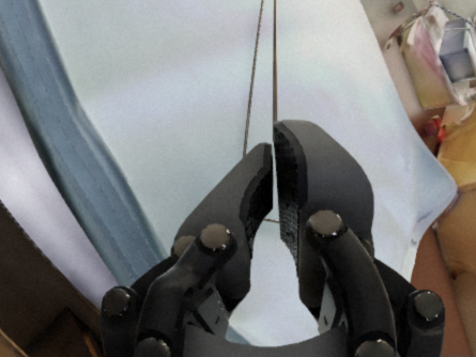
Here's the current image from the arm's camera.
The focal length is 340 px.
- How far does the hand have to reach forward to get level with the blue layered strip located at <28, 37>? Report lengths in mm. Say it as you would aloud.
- twenty-five millimetres
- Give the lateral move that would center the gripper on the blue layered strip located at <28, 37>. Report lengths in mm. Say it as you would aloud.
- left one hundred ten millimetres
